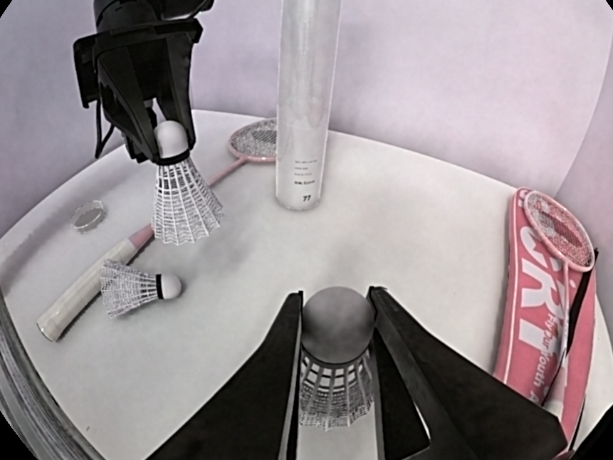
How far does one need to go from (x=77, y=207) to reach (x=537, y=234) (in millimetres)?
794

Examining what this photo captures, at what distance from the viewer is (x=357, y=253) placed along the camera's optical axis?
0.303 meters

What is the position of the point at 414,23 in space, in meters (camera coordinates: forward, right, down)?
(0.371, 0.230, -0.432)

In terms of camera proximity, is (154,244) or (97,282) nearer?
(97,282)

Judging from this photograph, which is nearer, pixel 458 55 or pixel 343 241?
pixel 343 241

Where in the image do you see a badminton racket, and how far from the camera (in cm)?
(79, 293), 19.1 cm

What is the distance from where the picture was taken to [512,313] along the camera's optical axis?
0.205 m

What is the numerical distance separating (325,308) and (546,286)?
1.175 feet

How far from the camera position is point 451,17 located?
329 millimetres

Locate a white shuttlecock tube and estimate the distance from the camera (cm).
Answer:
(300, 161), 30.1 cm

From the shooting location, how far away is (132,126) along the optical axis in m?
0.137

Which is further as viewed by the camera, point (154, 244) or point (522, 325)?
point (154, 244)

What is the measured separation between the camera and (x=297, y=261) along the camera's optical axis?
0.287m

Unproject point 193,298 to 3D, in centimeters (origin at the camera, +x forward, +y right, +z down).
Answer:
(23.9, -11.8, 7.2)

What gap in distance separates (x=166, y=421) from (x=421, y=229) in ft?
1.251

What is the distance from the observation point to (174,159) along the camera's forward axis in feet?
0.463

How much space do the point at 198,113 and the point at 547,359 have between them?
0.908 m

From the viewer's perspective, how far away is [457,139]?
505 mm

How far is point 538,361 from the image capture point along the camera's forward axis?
157 mm
